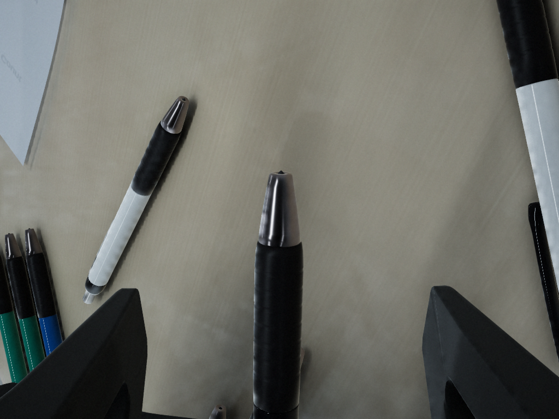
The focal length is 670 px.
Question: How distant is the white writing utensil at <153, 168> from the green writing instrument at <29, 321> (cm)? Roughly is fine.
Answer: In the real scene, the green writing instrument at <29, 321> and the white writing utensil at <153, 168> are separated by 18 cm, point to point.

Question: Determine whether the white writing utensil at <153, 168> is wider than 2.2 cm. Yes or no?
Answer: No

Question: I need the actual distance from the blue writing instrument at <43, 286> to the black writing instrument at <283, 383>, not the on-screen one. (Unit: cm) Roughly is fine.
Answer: The actual distance between the blue writing instrument at <43, 286> and the black writing instrument at <283, 383> is close to 29 cm.

